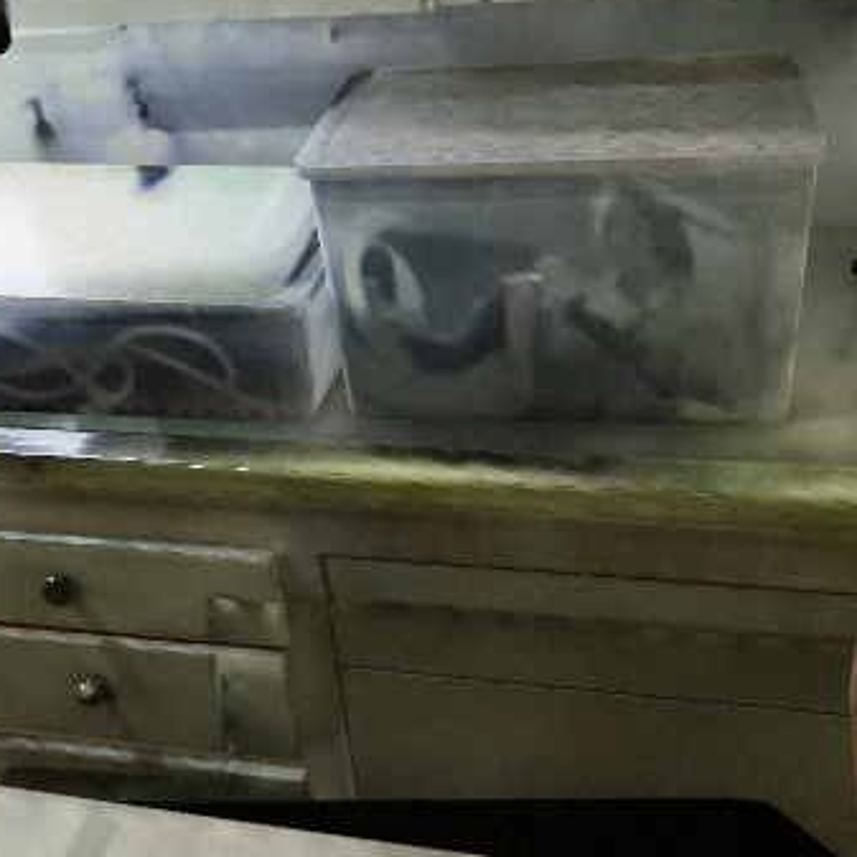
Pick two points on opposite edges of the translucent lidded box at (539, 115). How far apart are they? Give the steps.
Actual span ≈ 42.4 cm
Endpoints: (320, 121), (813, 109)
Span in pixels = √((813 - 320)² + (121 - 109)²) = 493 px
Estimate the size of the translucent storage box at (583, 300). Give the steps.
Actual span ≈ 39.6 cm
Endpoints: (333, 308), (800, 294)
Span in pixels = √((800 - 333)² + (308 - 294)²) = 467 px
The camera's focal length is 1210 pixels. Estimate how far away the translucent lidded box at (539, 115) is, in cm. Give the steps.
Depth = focal length × actual span / span in pixels = 1210 × 42.4 / 493 = 104.1 cm
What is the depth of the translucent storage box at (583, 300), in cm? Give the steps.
Depth = focal length × actual span / span in pixels = 1210 × 39.6 / 467 = 102.6 cm
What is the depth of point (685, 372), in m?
1.05
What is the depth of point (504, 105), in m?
1.09
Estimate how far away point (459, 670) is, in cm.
117.4
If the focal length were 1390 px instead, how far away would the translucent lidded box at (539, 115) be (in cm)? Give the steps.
Depth = focal length × actual span / span in pixels = 1390 × 42.4 / 493 = 119.5 cm
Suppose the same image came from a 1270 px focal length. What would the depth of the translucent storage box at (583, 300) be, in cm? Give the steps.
Depth = focal length × actual span / span in pixels = 1270 × 39.6 / 467 = 107.7 cm
